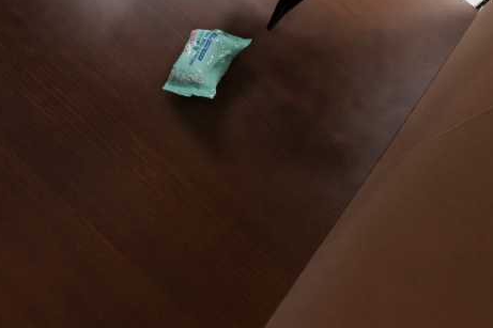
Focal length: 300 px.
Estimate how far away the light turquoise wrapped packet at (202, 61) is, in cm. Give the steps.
True size: about 5.6 cm
Opposite edges: (183, 51), (224, 72)
Apparent size = sqrt((224 - 183)^2 + (72 - 51)^2) = 46 px
Distance from the camera = focal length * true size / apparent size = 300 * 5.6 / 46 = 36.5 cm
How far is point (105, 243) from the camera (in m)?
0.33
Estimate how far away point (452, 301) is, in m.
0.12
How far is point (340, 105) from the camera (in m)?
0.43
